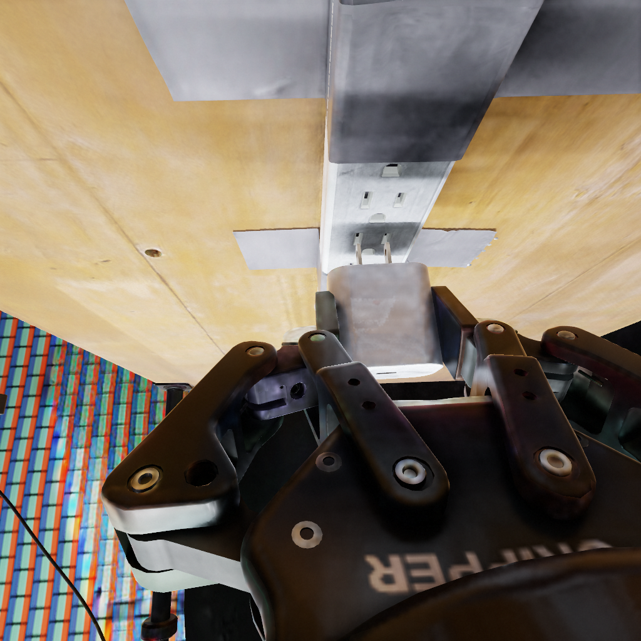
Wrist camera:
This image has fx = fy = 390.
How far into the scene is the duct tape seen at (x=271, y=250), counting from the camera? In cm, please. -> About 23.5 centimetres.
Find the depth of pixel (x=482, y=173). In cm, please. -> About 17.8 centimetres.
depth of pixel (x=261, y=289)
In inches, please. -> About 11.6 inches.
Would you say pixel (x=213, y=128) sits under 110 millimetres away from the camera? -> No.
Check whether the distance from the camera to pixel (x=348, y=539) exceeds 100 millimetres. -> No.
